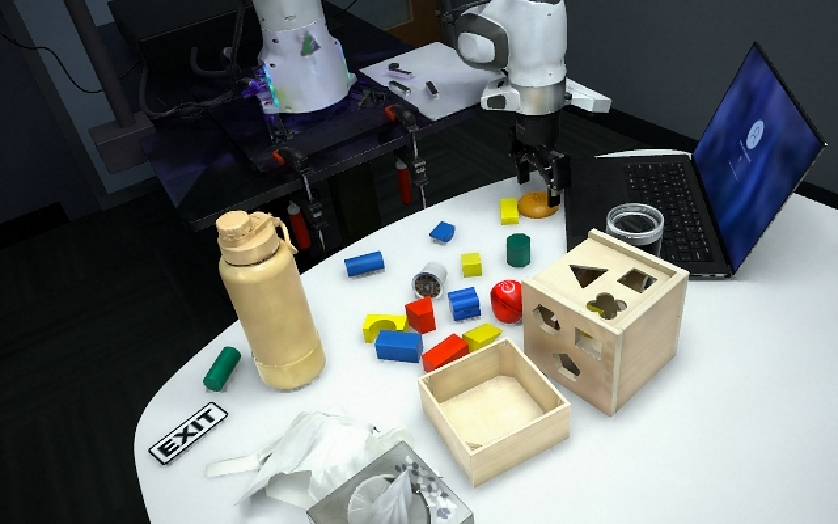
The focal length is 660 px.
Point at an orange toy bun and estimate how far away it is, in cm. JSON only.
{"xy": [534, 203], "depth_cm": 114.3}
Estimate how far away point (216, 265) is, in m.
2.347
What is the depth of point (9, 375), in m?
2.029
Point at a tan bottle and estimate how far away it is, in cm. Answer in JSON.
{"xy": [278, 280], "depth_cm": 79.6}
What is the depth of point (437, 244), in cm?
111.8
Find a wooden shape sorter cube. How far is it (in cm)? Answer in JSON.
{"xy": [592, 379], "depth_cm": 79.0}
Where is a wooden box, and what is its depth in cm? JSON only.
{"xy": [489, 430], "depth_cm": 80.5}
